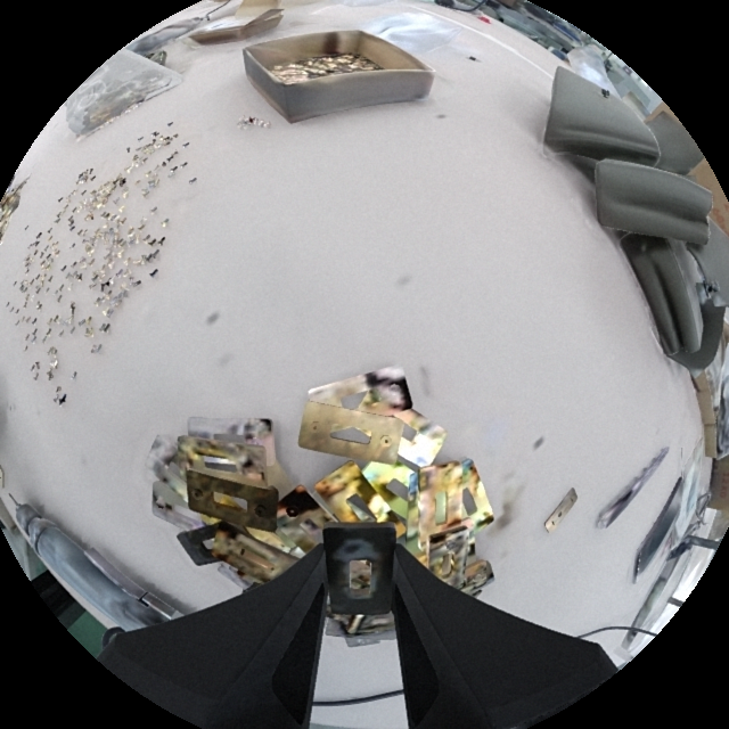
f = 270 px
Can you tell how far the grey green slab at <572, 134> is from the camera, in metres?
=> 0.149 m
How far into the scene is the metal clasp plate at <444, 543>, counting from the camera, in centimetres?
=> 11.3 cm
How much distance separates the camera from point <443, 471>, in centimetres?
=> 12.0 cm
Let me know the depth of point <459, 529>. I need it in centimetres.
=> 11.5 cm
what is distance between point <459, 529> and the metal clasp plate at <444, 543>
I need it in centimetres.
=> 1.1 cm
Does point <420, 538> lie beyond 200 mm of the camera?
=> no
